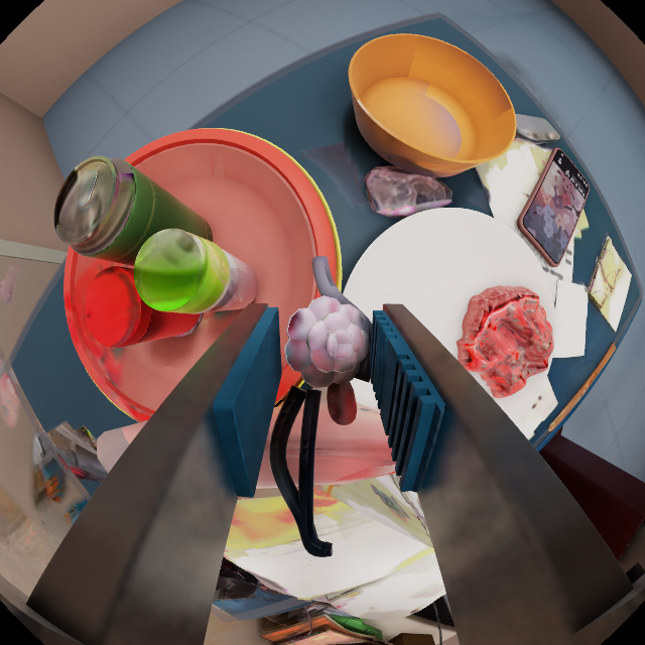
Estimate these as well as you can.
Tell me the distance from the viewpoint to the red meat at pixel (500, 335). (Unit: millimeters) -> 249 mm
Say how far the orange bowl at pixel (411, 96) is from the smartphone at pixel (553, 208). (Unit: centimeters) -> 21.6 cm
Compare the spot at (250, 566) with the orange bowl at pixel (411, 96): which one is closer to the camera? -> The spot at (250, 566)
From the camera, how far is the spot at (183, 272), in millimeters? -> 113 mm
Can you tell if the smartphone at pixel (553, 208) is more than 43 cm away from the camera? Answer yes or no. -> No
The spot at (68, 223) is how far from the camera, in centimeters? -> 10.0 cm
